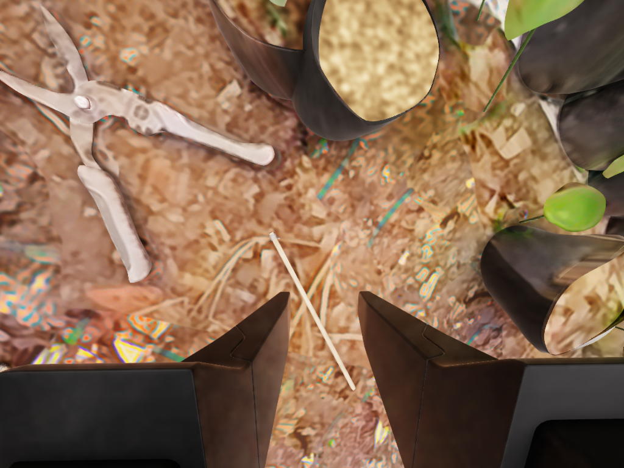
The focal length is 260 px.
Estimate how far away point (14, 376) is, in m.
0.033
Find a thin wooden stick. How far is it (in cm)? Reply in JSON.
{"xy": [275, 241], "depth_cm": 26.2}
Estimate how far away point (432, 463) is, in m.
0.056
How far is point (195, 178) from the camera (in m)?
0.236
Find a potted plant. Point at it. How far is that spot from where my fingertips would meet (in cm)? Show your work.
Where the fingertips would meet: pixel (324, 304), depth ≈ 10.9 cm
Potted plant: pixel (535, 274), depth ≈ 23.8 cm
Ahead = object depth − fingertip depth = 23.8 − 10.9 = 12.9 cm
Right of the fingertips ≈ 19.6 cm
Down from the fingertips ≈ 0.8 cm
Distance = √(ahead² + right² + down²) = √(12.9² + 19.6² + 0.8²) = 23.5 cm
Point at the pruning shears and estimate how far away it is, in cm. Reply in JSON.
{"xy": [99, 184], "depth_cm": 20.3}
